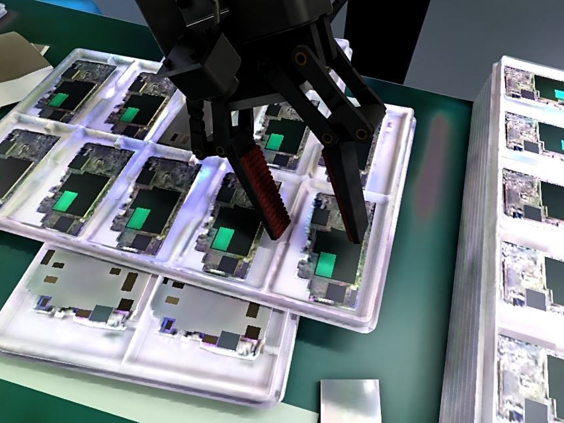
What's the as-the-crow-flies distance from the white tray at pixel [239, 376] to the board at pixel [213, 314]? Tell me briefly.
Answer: About 1.9 in, straight-line.
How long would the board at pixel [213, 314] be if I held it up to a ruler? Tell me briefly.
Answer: Roughly 3.6 in at its longest.
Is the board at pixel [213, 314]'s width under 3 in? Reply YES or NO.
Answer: YES
